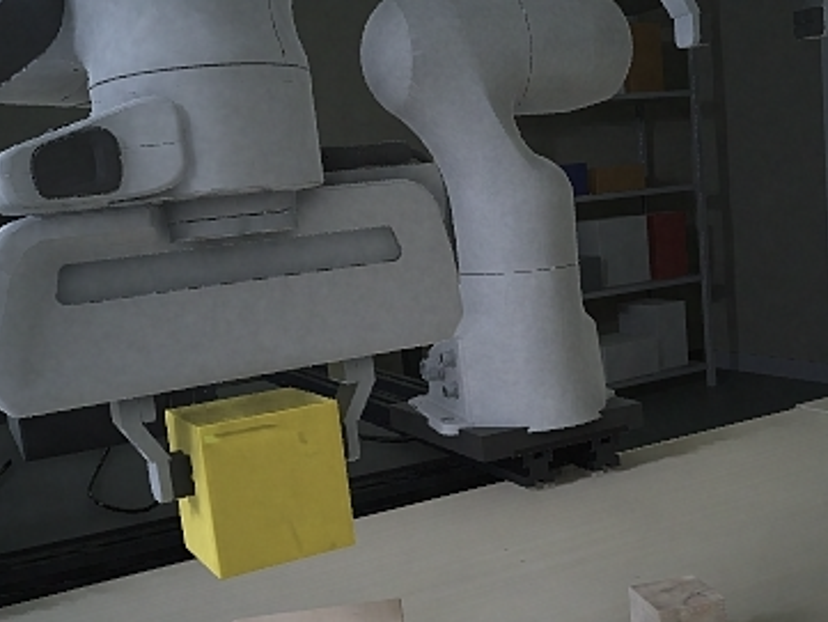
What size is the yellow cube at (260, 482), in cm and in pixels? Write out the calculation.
Physical size ~ 6.2 cm
Endpoints: (195, 493), (346, 469)
Apparent size = sqrt((346 - 195)**2 + (493 - 469)**2) = 153 px
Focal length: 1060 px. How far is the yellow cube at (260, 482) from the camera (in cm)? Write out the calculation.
Distance from the camera = focal length * physical size / apparent size = 1060 * 6.2 / 153 = 43.0 cm
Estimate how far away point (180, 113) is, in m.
0.393
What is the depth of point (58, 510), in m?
1.000
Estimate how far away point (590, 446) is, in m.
0.974
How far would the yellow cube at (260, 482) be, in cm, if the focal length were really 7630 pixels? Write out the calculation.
Distance from the camera = focal length * physical size / apparent size = 7630 * 6.2 / 153 = 309.2 cm
